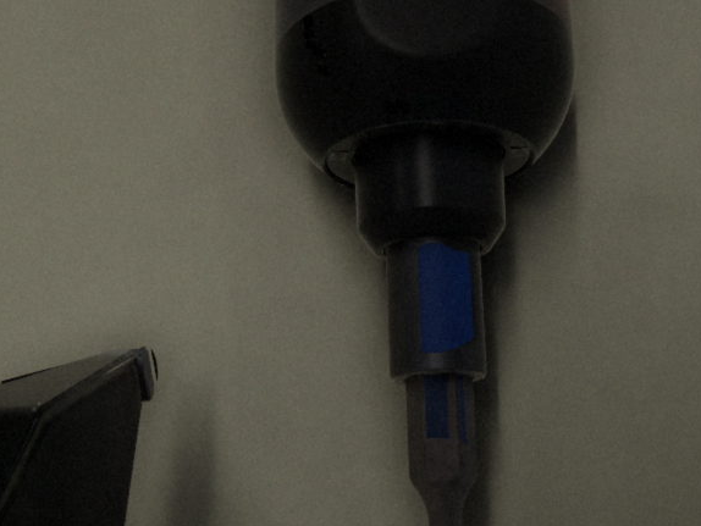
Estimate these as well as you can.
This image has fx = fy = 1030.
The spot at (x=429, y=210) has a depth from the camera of 11 centimeters.
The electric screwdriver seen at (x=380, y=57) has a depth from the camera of 10 centimeters.
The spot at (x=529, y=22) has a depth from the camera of 10 centimeters.
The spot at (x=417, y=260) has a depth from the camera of 11 centimeters.
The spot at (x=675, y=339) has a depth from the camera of 13 centimeters.
